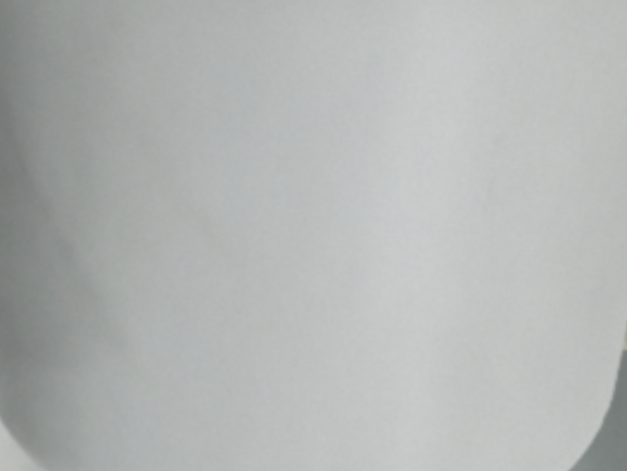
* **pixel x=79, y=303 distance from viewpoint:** 7.0 inches
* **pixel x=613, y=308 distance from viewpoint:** 7.5 inches
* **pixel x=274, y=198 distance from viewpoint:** 6.3 inches
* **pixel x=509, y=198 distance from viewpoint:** 6.5 inches
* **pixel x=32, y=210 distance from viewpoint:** 6.9 inches
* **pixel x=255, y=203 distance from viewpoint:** 6.3 inches
